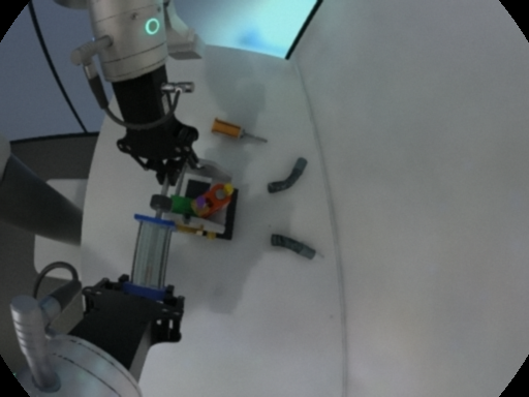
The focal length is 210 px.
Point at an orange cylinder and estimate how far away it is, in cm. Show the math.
Position in the image: (234, 132)
Edge pixels: (212, 124), (266, 142)
Size in the image = √((266 − 212)² + (142 − 124)²) = 57 px
Actual size ≈ 14.0 cm
Distance = focal length × actual size ÷ size in the image = 210 × 14.0 ÷ 57 = 51.6 cm
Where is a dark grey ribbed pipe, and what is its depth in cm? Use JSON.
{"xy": [301, 162], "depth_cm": 52.1}
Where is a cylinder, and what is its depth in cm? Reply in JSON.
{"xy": [158, 232], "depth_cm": 20.6}
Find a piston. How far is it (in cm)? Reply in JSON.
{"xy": [157, 203], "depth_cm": 21.5}
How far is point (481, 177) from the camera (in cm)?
18.8
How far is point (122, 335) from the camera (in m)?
0.088
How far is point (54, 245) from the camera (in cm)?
60.3
